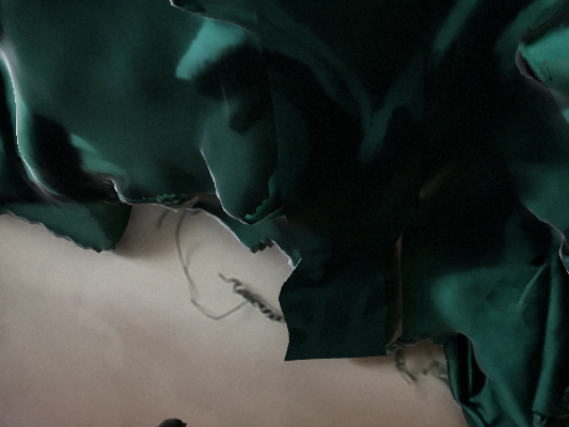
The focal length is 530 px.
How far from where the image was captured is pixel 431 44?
0.371 feet

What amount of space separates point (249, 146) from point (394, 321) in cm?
7.3

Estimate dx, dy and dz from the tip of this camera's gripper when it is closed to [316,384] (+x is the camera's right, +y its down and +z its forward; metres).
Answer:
(0.010, 0.021, 0.101)

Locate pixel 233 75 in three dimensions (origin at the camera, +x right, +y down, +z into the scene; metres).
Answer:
(-0.011, -0.031, 0.119)

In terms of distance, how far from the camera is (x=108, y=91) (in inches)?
5.09

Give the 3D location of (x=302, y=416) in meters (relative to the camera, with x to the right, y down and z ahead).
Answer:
(0.007, 0.076, 0.201)

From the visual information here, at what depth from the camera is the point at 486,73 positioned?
11.6 centimetres

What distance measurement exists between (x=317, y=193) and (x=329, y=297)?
4.1cm

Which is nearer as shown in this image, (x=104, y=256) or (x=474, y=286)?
(x=474, y=286)

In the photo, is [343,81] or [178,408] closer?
[343,81]

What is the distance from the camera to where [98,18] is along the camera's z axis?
121 millimetres

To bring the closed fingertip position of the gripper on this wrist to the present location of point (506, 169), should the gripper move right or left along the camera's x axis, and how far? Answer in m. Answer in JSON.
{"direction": "right", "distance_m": 0.056}

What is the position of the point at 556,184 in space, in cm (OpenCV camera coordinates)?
(6.8, -0.7, 13.1)

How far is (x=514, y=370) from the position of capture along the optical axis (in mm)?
169

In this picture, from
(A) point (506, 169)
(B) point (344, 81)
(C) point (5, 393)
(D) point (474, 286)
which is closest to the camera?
(B) point (344, 81)

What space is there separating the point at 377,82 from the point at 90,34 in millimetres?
66

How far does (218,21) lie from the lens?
112mm

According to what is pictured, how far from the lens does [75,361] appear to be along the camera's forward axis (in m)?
0.21

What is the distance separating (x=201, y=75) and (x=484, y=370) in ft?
0.43

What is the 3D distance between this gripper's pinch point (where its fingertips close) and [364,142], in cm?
6.5

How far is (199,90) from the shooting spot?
126 mm

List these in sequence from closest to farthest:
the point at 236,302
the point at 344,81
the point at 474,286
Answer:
1. the point at 344,81
2. the point at 474,286
3. the point at 236,302

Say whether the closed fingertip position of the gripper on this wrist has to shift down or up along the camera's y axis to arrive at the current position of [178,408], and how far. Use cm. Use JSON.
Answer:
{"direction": "down", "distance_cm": 3.3}

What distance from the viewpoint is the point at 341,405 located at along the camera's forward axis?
0.20 meters

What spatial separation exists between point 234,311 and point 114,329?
4.7 centimetres

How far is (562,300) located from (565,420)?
4.5 centimetres

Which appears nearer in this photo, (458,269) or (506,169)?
(506,169)
